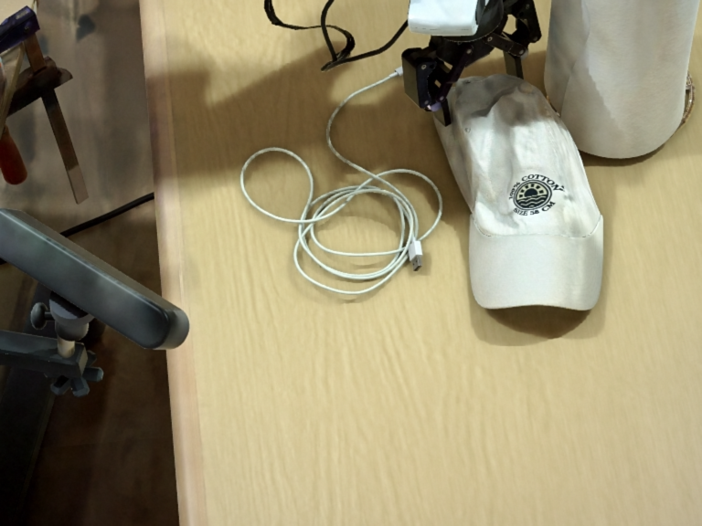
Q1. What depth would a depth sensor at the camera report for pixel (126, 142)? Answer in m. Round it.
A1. 3.3 meters

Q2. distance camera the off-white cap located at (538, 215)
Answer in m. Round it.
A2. 2.1 meters

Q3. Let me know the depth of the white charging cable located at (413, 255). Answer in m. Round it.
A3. 2.2 meters

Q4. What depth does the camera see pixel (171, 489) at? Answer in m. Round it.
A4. 2.9 meters

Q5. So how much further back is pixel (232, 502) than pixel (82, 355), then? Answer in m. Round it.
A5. 0.4 meters

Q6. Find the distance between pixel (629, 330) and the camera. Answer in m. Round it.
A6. 2.1 meters

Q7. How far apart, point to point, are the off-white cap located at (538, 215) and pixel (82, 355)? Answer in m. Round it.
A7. 0.6 meters

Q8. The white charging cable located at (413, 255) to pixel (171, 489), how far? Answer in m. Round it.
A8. 0.9 meters

